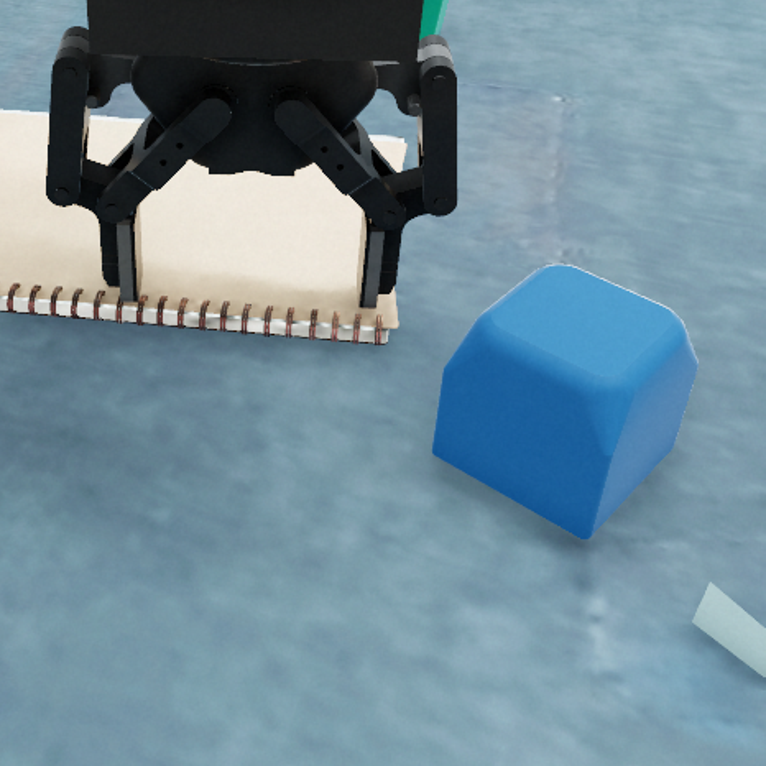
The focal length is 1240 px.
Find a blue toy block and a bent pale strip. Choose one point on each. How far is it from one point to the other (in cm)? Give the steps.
Blue toy block: pixel (595, 398), depth ≈ 37.3 cm
Bent pale strip: pixel (714, 609), depth ≈ 36.6 cm
Gap in the image plane ≈ 7.0 cm
Depth gap = 37.3 - 36.6 = 0.7 cm
Distance = √(gap in the image plane² + depth gap²) = √(7.0² + 0.7²) = 7.0 cm
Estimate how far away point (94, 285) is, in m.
0.494
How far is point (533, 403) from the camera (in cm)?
38.7
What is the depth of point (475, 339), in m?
0.396
